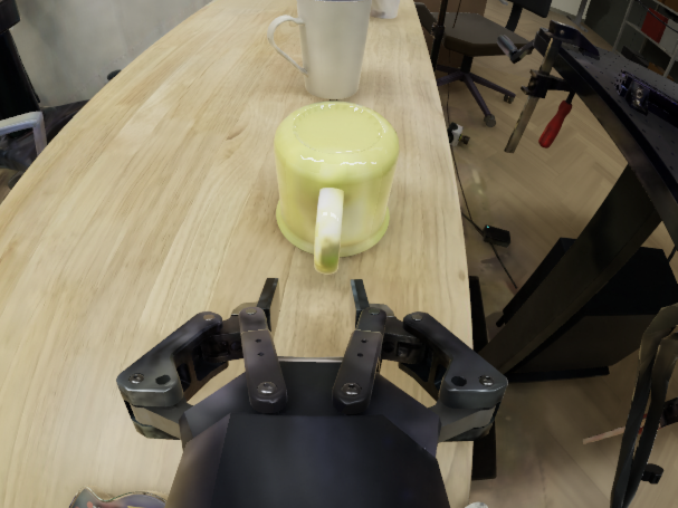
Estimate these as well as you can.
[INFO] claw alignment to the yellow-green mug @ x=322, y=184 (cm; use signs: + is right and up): [+0.5, +5.7]
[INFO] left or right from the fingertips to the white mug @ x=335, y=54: right
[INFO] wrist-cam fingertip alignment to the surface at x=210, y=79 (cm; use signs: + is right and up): [-15.2, +16.6]
